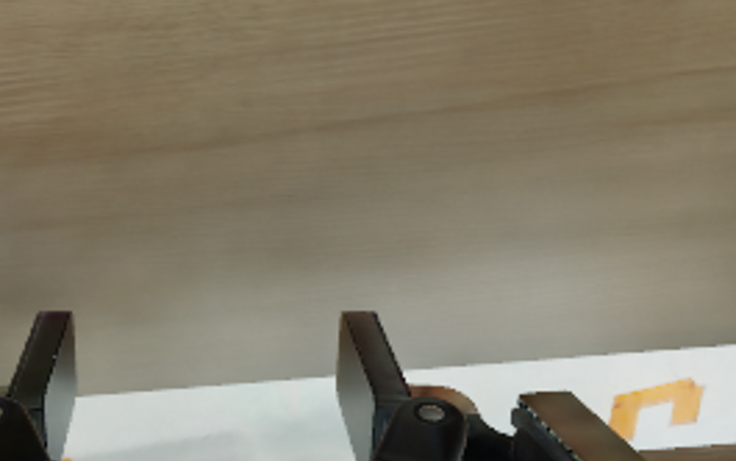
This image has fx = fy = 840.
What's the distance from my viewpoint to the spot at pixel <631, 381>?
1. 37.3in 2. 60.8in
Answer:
2.
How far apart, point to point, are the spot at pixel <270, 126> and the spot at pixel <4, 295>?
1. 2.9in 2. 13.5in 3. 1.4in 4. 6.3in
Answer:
4.
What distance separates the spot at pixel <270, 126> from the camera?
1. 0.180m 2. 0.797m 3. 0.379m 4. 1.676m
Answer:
3.
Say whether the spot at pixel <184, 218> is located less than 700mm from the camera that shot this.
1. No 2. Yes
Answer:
2.
